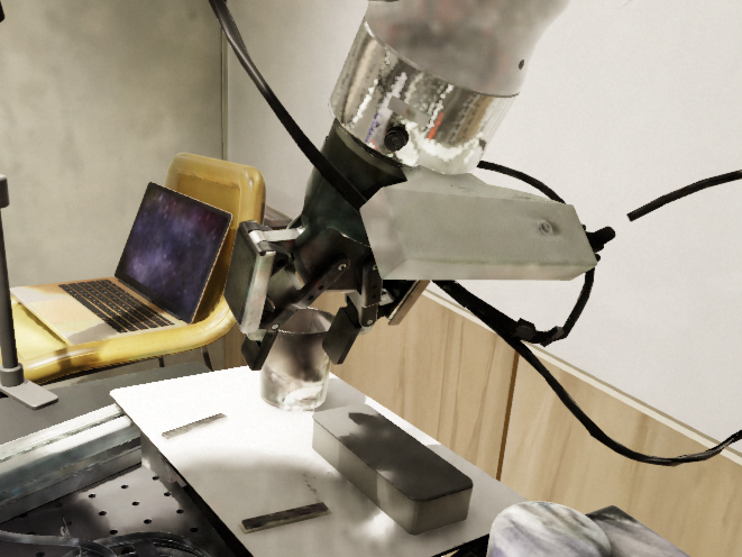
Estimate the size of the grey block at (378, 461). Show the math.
Actual size ≈ 13.3 cm
Edges: (313, 413), (461, 521)
Size in the image = √((461 − 313)² + (521 − 413)²) = 183 px
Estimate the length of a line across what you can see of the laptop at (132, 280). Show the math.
Actual size ≈ 34.5 cm
Edges: (60, 336), (224, 211)
Size in the image = √((224 − 60)² + (336 − 211)²) = 206 px
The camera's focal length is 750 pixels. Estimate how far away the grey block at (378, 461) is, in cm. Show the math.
Depth = focal length × actual size ÷ size in the image = 750 × 13.3 ÷ 183 = 54.5 cm
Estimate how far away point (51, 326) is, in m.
1.23
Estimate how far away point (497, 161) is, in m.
0.89
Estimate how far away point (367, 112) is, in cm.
36.7
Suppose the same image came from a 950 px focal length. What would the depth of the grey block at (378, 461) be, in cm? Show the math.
Depth = focal length × actual size ÷ size in the image = 950 × 13.3 ÷ 183 = 69.0 cm
